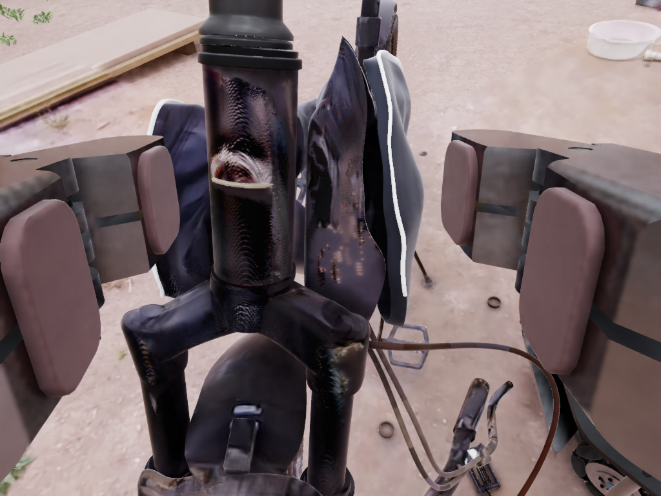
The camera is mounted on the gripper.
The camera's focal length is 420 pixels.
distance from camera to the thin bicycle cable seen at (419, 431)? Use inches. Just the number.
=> 14
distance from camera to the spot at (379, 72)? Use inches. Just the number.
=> 10
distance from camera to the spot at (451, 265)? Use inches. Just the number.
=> 49
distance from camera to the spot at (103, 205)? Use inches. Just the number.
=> 4
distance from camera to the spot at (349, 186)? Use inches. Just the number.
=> 9
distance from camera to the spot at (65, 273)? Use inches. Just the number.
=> 3
